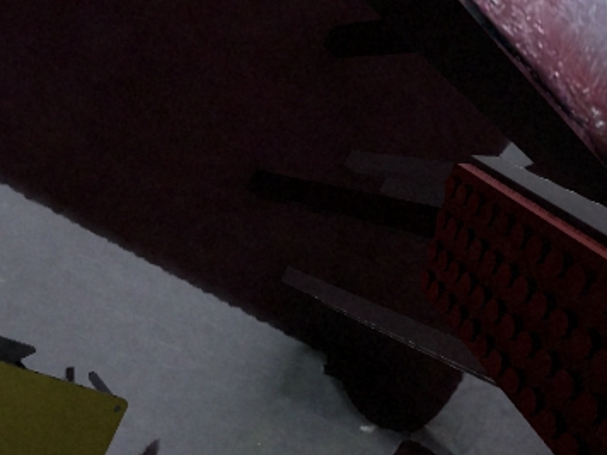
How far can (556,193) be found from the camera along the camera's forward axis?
3.42 inches

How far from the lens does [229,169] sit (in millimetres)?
1384

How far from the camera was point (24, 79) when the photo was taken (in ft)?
3.508

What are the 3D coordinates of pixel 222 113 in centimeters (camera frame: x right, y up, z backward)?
(-19.3, 24.4, -134.5)

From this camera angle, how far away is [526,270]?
0.082 m

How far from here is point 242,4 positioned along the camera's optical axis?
52.13 inches

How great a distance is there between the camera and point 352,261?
1667mm

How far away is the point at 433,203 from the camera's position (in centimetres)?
155.6

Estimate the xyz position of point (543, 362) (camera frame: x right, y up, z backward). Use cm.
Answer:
(2.4, -1.5, -7.5)

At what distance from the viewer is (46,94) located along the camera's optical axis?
1.100 m

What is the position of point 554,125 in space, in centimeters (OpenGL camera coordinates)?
(11.1, 4.6, -34.1)

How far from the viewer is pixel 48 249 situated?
1.156m
